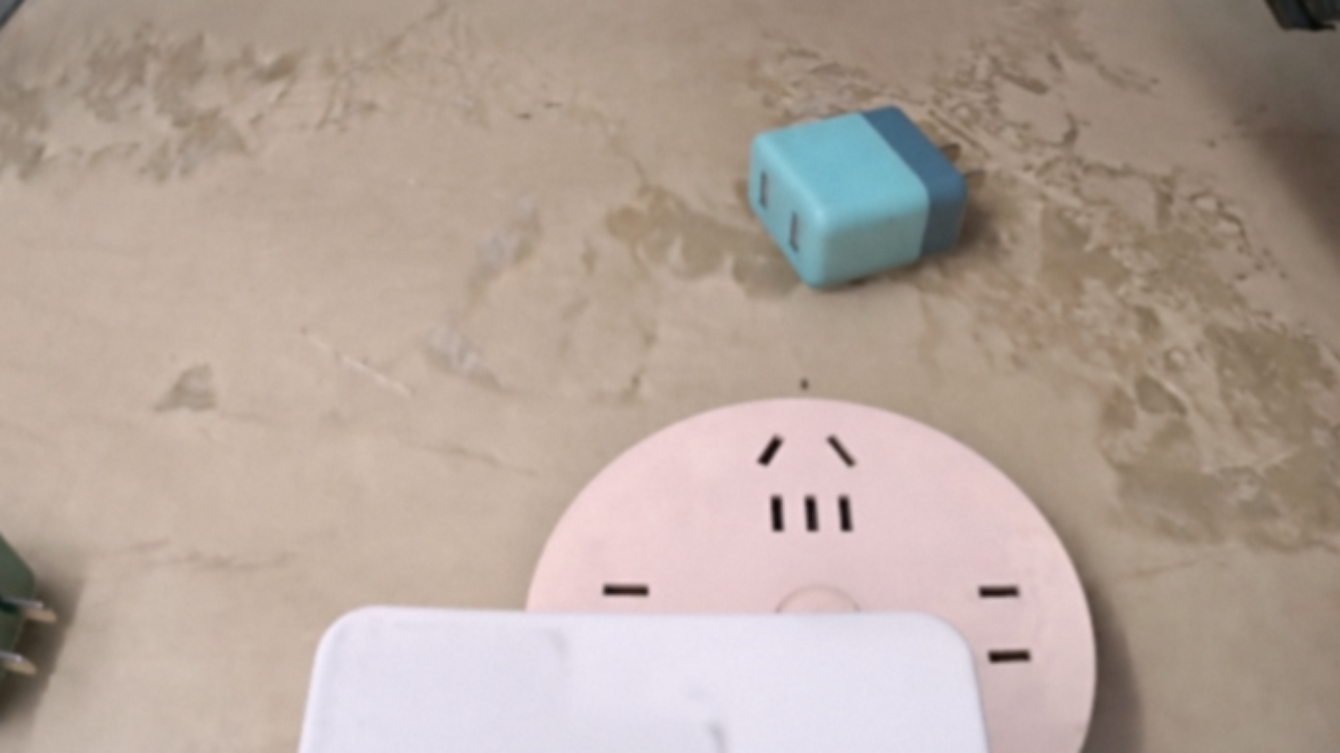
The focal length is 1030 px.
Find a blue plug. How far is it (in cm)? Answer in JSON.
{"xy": [859, 206], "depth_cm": 24.4}
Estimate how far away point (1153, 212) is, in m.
0.28
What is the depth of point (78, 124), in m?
0.34
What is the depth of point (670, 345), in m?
0.25
